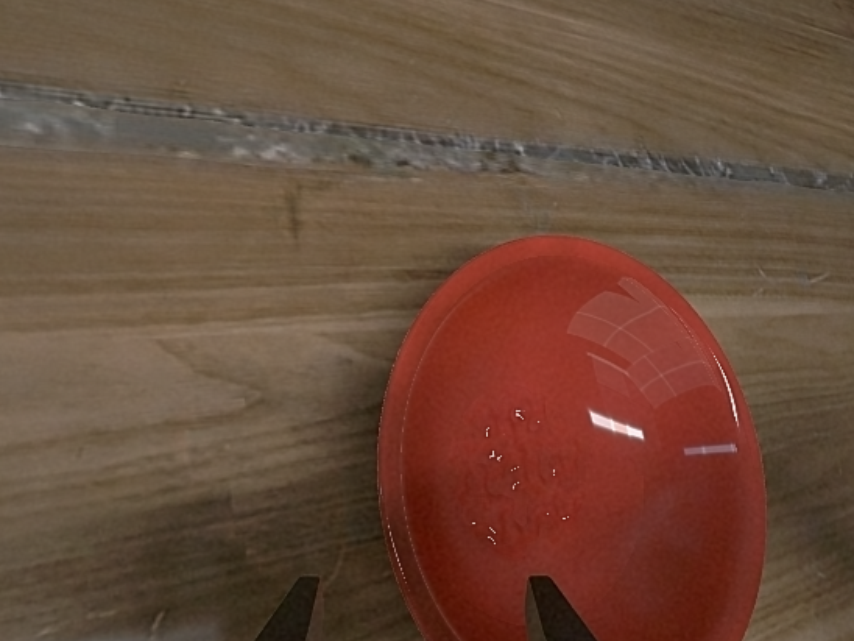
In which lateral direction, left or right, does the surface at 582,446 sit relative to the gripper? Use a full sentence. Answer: The lateral correction needed for the surface at 582,446 is to the right.
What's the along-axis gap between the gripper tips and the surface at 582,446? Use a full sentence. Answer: For the fingertips to be even with the surface at 582,446, the arm must advance 12.9 cm.
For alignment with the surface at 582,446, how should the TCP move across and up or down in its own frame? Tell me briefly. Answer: It's 7.0 cm to the right and 6.5 cm down.
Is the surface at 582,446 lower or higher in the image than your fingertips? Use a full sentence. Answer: The surface at 582,446 is higher in the image.
